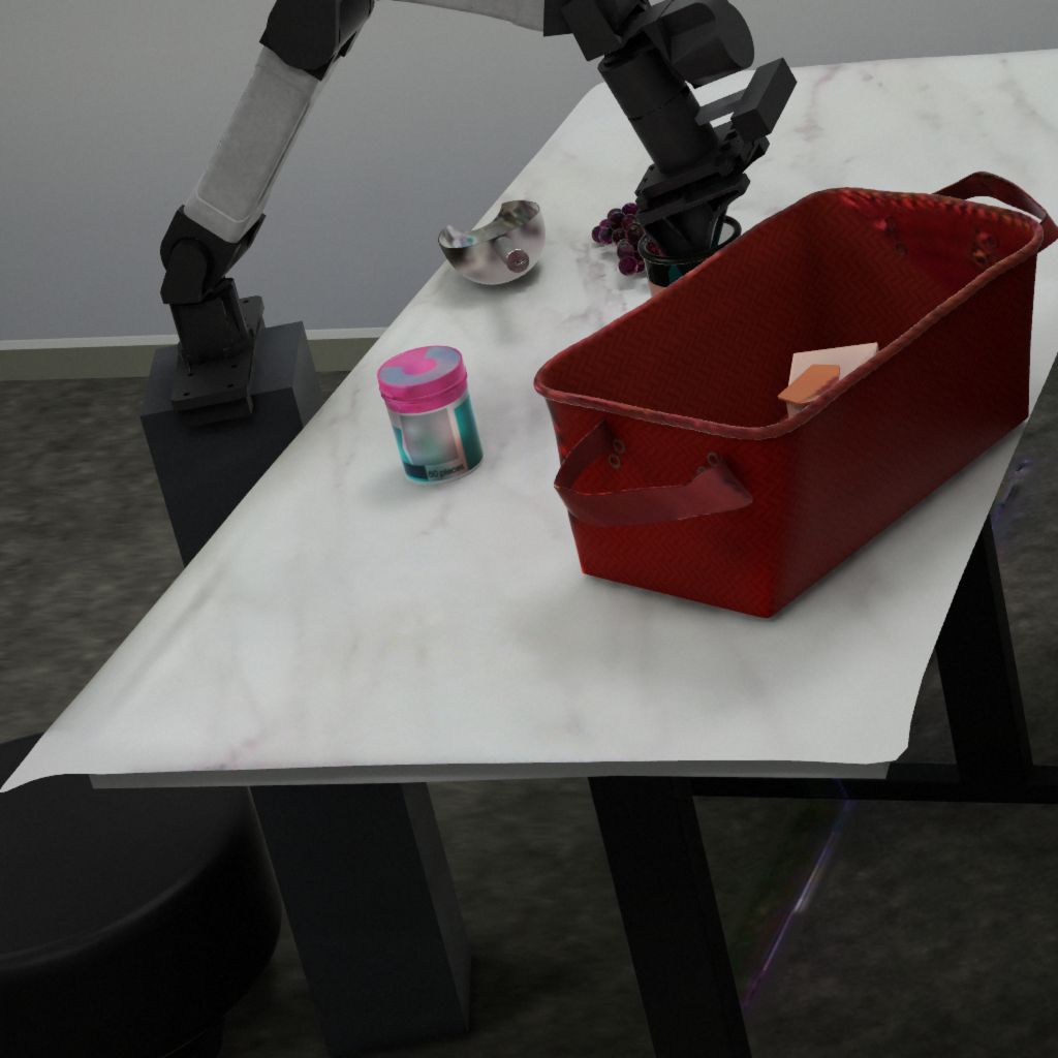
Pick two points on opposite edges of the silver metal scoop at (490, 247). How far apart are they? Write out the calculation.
Physical span ≈ 9.2 cm
Edges: (451, 264), (544, 226)
Span in pixels = √((544 − 451)² + (264 − 226)²) = 100 px
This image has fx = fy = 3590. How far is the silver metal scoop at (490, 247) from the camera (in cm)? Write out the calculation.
Depth = focal length × physical span ÷ span in pixels = 3590 × 9.2 ÷ 100 = 330.3 cm
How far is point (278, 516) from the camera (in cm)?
296.3
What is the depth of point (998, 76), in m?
3.462
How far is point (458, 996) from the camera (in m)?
3.495
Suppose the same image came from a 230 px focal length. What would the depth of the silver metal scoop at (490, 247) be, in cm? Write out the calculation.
Depth = focal length × physical span ÷ span in pixels = 230 × 9.2 ÷ 100 = 21.2 cm
